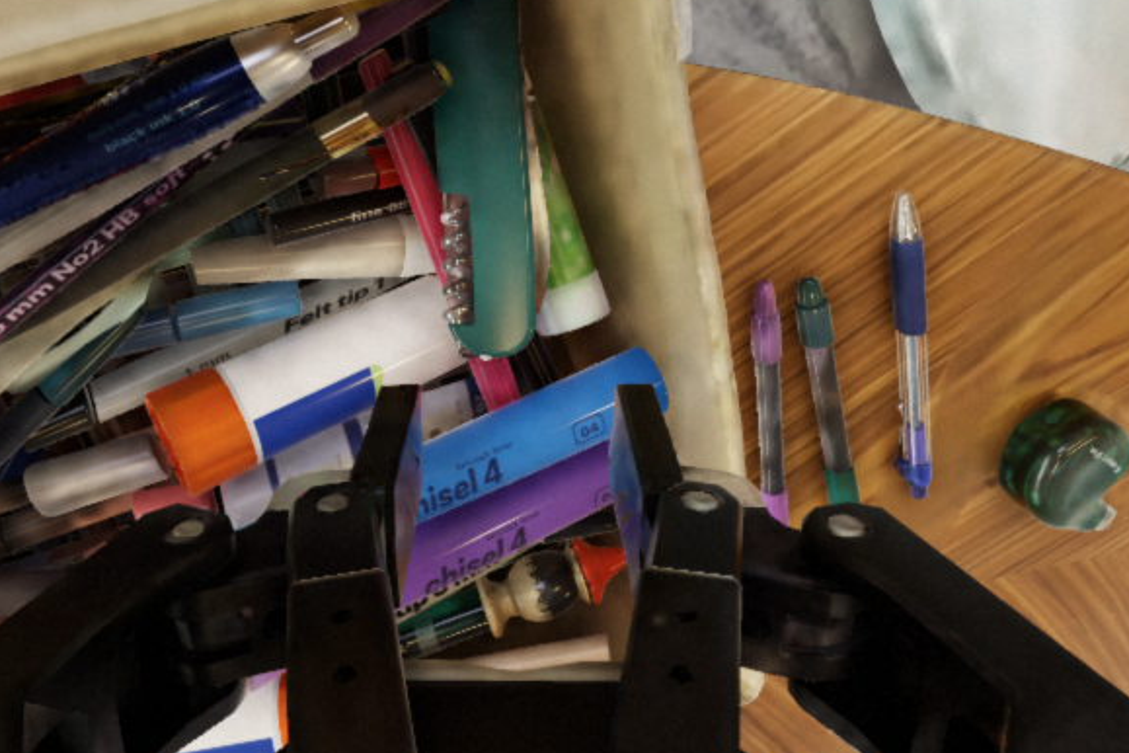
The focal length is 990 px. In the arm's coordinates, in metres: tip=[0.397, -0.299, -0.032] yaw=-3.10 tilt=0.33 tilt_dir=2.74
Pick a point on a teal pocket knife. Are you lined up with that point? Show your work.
Teal pocket knife: pixel (488, 139)
Going straight down, the gripper lands at: (454, 309)
Gap right in the image ≈ 0.011 m
Gap up in the image ≈ 0.036 m
Image right, in the arm's axes = (cos(yaw), sin(yaw)) = (cos(-3.10), sin(-3.10)) = (-0.999, -0.042)
Image up, in the arm's axes = (-sin(yaw), cos(yaw)) = (0.042, -0.999)
Move = gap right × image right + gap up × image up = 0.011 × (-0.999, -0.042) + 0.036 × (0.042, -0.999) = (-0.009, -0.036) m
Target = tip + move = (0.397, -0.299) + (-0.009, -0.036) = (0.388, -0.335) m
Length of the move = √((-0.009)² + (-0.036)²) = 0.037 m
Lined up (within 0.02 m)? 0.037 ≥ 0.02, so no
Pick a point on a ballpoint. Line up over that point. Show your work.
Ballpoint: pixel (80, 147)
Going straight down, the gripper lands at: (454, 309)
Gap right in the image ≈ -0.069 m
Gap up in the image ≈ 0.049 m
Image right, in the arm's axes = (cos(yaw), sin(yaw)) = (cos(-3.10), sin(-3.10)) = (-0.999, -0.042)
Image up, in the arm's axes = (-sin(yaw), cos(yaw)) = (0.042, -0.999)
Move = gap right × image right + gap up × image up = -0.069 × (-0.999, -0.042) + 0.049 × (0.042, -0.999) = (0.071, -0.046) m
Target = tip + move = (0.397, -0.299) + (0.071, -0.046) = (0.468, -0.345) m
Length of the move = √(0.071² + (-0.046)²) = 0.085 m
Lined up already (within 0.02 m)? 0.085 ≥ 0.02, so no
